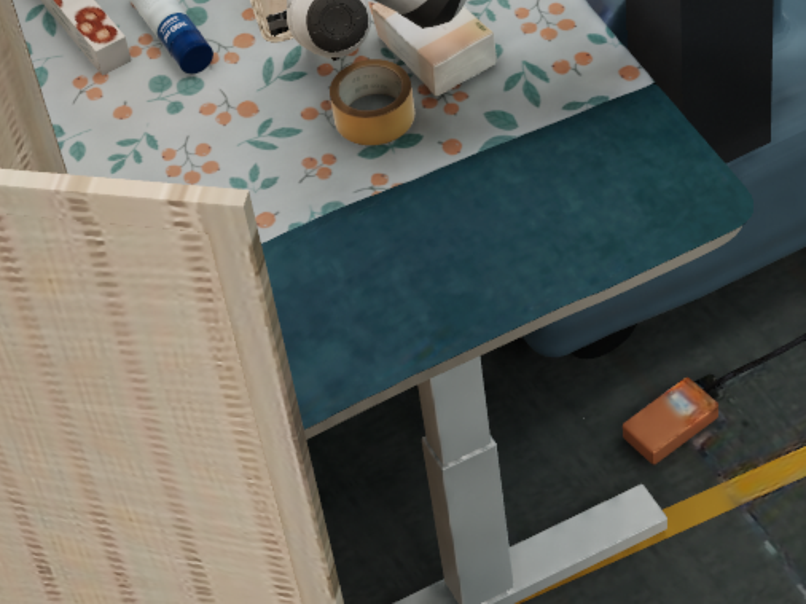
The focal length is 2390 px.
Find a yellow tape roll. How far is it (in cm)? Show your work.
Pixel: (384, 75)
Endpoints: (365, 60), (379, 144)
Size in the image = sqrt((379 - 365)^2 + (144 - 60)^2) = 85 px
Real size ≈ 10.8 cm
Depth = focal length * real size / size in the image = 2390 * 10.8 / 85 = 303.7 cm
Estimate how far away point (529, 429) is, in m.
3.501
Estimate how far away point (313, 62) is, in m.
2.988
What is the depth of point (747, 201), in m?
2.744
